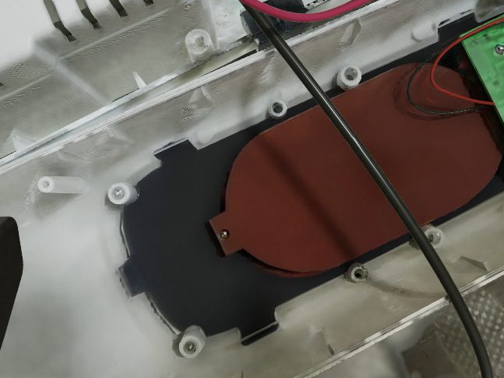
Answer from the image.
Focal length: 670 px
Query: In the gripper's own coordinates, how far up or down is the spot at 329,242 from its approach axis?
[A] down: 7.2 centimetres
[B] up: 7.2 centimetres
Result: [A]
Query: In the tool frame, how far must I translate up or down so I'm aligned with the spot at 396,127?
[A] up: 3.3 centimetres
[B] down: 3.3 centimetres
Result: [B]
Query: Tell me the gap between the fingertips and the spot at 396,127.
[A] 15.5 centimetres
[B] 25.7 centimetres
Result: [A]
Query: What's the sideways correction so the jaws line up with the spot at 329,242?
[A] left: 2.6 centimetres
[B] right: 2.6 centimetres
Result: [B]
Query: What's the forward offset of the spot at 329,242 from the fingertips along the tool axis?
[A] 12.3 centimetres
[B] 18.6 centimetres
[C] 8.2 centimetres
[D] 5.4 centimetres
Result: [A]
